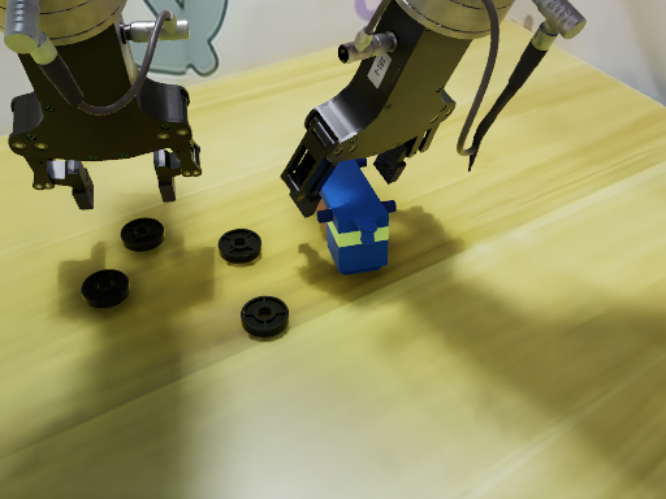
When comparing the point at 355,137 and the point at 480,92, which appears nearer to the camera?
the point at 480,92

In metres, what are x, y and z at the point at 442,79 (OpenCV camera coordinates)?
(0.057, -0.087, 0.359)

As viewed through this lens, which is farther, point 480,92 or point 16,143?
point 16,143

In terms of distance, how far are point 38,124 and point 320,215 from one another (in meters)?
0.156

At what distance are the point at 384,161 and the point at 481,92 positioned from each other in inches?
6.85

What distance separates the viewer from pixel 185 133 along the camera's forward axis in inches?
14.12

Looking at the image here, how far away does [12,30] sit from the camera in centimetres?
22.4

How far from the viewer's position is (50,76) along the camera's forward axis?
25.1cm

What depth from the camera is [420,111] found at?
0.376 meters

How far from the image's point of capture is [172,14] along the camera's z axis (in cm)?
29.9

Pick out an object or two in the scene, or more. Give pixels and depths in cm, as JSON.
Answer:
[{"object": "black wheel", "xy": [102, 298], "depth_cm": 39.8}]

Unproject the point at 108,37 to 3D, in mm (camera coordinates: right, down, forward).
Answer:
(-95, -90, 294)

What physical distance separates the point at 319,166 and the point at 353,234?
2.03 inches

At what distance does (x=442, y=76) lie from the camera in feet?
1.166

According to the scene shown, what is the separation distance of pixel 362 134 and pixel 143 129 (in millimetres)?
110

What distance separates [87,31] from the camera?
10.78 inches

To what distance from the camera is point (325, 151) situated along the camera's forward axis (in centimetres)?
36.1

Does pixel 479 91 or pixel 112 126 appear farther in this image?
pixel 112 126
